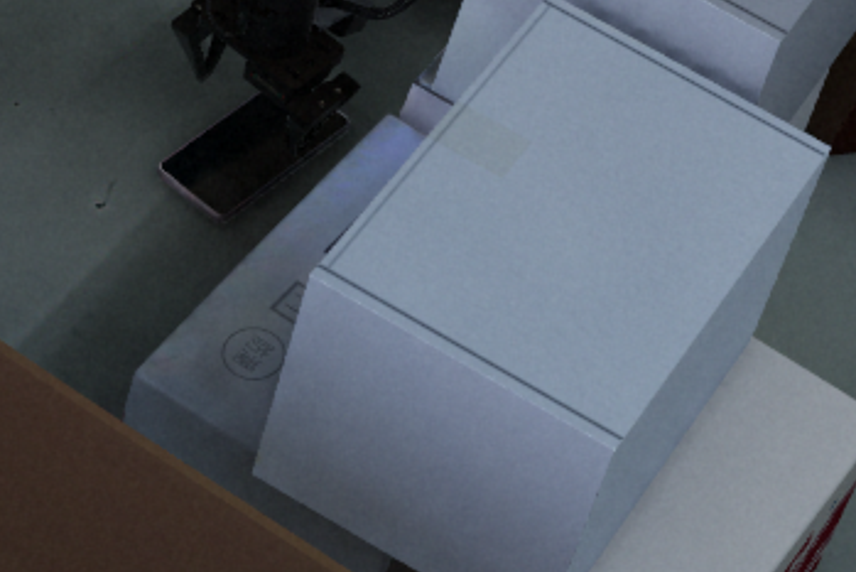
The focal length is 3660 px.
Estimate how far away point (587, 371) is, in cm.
237.0
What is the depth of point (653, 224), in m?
2.472
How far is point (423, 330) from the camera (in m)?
2.364
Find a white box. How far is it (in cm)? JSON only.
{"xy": [474, 371], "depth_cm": 235.2}
